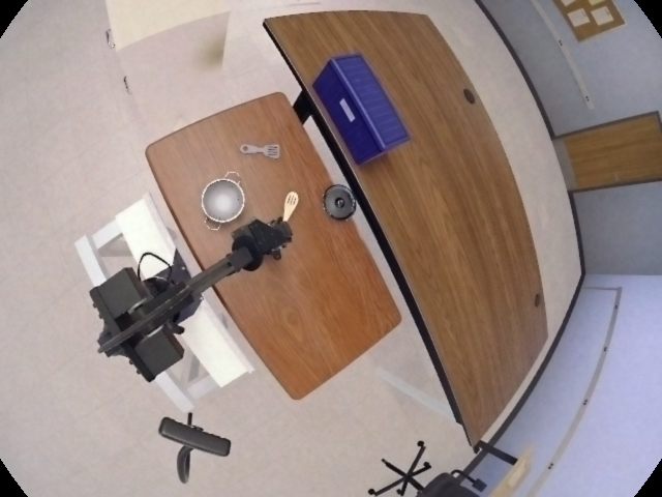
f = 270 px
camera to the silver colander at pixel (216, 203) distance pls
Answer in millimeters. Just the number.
567
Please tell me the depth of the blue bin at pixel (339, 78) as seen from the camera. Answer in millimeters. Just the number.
483
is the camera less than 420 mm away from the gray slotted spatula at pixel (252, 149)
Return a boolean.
false
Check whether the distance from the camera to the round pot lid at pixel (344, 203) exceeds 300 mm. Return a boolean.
true
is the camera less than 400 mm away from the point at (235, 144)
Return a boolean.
false
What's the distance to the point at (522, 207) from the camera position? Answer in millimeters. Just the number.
947
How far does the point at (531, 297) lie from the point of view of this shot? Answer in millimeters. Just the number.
972
